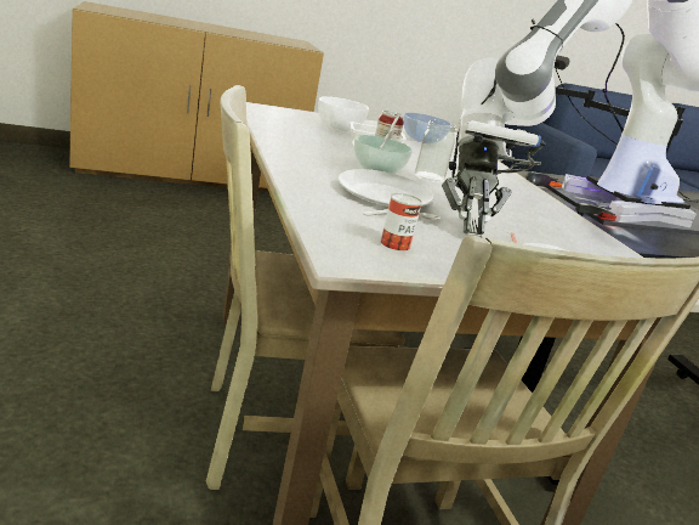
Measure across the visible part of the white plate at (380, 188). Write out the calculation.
Actual size ~ 20.5 cm
Edges: (338, 179), (432, 198)
Apparent size = sqrt((432 - 338)**2 + (198 - 179)**2) = 96 px
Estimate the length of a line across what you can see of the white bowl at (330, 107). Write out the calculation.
Actual size ~ 13.7 cm
Edges: (318, 111), (365, 120)
Apparent size = sqrt((365 - 318)**2 + (120 - 111)**2) = 48 px
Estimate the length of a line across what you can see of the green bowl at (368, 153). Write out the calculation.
Actual size ~ 12.9 cm
Edges: (354, 150), (410, 158)
Apparent size = sqrt((410 - 354)**2 + (158 - 150)**2) = 57 px
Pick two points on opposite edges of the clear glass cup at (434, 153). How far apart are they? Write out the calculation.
Actual size ~ 15.1 cm
Edges: (428, 181), (443, 121)
Apparent size = sqrt((443 - 428)**2 + (181 - 121)**2) = 62 px
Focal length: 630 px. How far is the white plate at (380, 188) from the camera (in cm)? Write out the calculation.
Distance = focal length * actual size / apparent size = 630 * 20.5 / 96 = 134.5 cm
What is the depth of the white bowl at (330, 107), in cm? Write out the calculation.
Distance = focal length * actual size / apparent size = 630 * 13.7 / 48 = 179.8 cm
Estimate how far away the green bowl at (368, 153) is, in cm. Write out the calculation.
Distance = focal length * actual size / apparent size = 630 * 12.9 / 57 = 142.6 cm
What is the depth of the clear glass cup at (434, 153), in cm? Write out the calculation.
Distance = focal length * actual size / apparent size = 630 * 15.1 / 62 = 153.4 cm
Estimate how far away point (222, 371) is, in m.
1.812
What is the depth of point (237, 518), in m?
1.435
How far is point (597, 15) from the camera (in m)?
1.159
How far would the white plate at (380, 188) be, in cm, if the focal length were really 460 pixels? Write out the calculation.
Distance = focal length * actual size / apparent size = 460 * 20.5 / 96 = 98.2 cm
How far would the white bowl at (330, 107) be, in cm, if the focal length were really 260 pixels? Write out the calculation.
Distance = focal length * actual size / apparent size = 260 * 13.7 / 48 = 74.2 cm
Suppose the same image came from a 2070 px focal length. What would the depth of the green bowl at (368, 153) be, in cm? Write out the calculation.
Distance = focal length * actual size / apparent size = 2070 * 12.9 / 57 = 468.5 cm
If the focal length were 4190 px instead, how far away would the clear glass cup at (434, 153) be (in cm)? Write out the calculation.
Distance = focal length * actual size / apparent size = 4190 * 15.1 / 62 = 1020.5 cm
